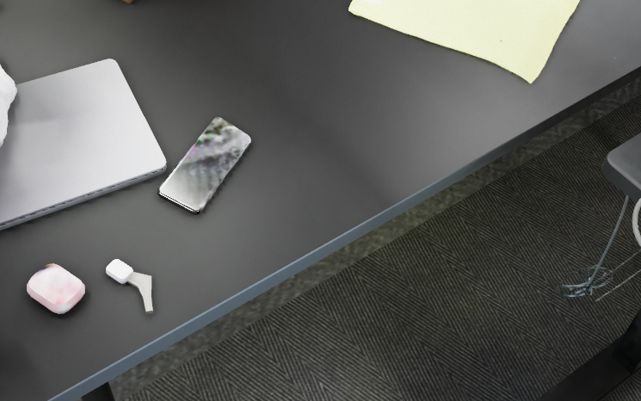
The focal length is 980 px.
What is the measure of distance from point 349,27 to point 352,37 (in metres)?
0.022

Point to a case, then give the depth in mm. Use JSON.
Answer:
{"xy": [46, 289], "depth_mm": 1115}

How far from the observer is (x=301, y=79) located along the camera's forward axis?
1415mm

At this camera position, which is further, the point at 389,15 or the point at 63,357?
the point at 389,15

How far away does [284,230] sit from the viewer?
4.057 feet

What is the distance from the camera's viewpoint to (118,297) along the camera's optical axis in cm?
114.8

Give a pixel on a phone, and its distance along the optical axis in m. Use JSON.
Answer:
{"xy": [217, 152], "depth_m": 1.297}

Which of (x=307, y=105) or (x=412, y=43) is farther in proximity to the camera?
(x=412, y=43)

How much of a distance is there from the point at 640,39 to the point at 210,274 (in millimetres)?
821

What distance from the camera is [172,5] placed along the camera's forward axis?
149.0 centimetres

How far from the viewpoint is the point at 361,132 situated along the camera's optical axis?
135.9 centimetres

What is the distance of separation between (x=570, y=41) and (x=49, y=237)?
848mm

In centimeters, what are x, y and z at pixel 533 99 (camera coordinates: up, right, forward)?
(14.9, 31.3, 144.0)

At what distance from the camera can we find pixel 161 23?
1.461 metres

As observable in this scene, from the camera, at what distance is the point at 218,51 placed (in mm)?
1435

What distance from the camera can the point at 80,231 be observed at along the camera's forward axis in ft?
3.948

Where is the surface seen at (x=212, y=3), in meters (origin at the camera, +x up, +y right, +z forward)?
(0.301, -0.166, 1.502)

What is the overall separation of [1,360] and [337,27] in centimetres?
71.0

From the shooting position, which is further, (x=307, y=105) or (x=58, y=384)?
(x=307, y=105)
